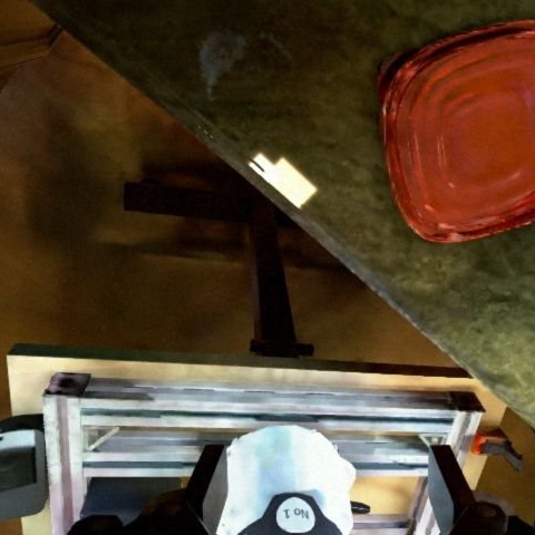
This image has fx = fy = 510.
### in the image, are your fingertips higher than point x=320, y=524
yes

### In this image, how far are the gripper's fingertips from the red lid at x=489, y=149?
about 0.284 m

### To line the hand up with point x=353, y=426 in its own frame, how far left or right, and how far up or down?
right 0.032 m, then down 0.185 m

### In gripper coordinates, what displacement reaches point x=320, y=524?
left 0.007 m, then down 0.213 m, then forward 0.244 m

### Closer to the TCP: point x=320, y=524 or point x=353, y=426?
point x=320, y=524

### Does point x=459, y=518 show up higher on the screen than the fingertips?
no

